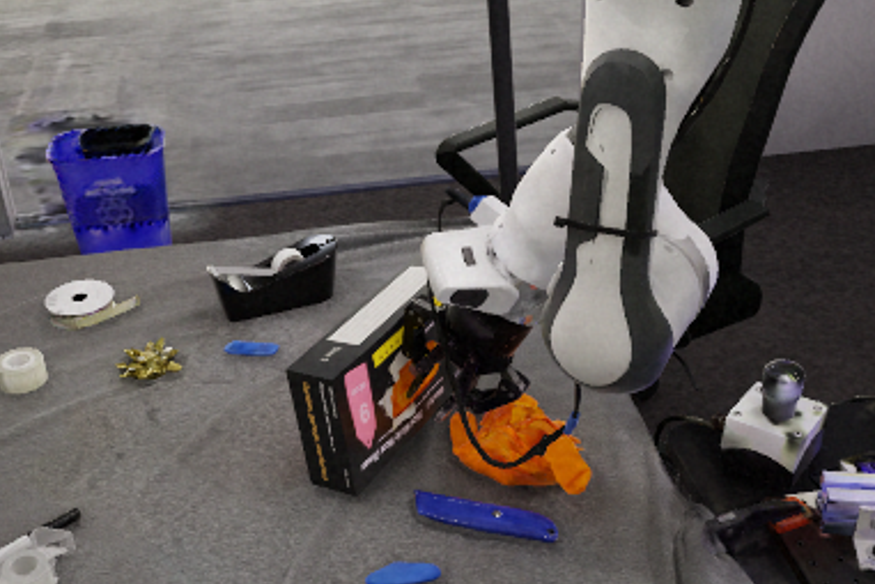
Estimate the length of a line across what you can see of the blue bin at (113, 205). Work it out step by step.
Actual span: about 23.6 cm
Edges: (62, 194), (165, 183)
Span in pixels = sqrt((165 - 62)^2 + (194 - 183)^2) = 104 px
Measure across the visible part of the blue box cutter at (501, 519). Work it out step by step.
Actual span: about 13.0 cm
Edges: (416, 505), (555, 528)
Span in pixels = sqrt((555 - 416)^2 + (528 - 505)^2) = 141 px
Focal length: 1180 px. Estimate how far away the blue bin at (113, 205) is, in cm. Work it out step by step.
Depth = focal length * actual span / span in pixels = 1180 * 23.6 / 104 = 267.8 cm
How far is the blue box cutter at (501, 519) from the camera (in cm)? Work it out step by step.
Depth = focal length * actual span / span in pixels = 1180 * 13.0 / 141 = 108.8 cm
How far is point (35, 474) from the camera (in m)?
1.183
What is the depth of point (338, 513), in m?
1.112
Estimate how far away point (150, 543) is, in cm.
108.9
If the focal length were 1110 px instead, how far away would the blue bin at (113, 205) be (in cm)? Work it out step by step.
Depth = focal length * actual span / span in pixels = 1110 * 23.6 / 104 = 251.9 cm
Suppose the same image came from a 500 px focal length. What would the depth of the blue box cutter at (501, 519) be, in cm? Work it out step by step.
Depth = focal length * actual span / span in pixels = 500 * 13.0 / 141 = 46.1 cm
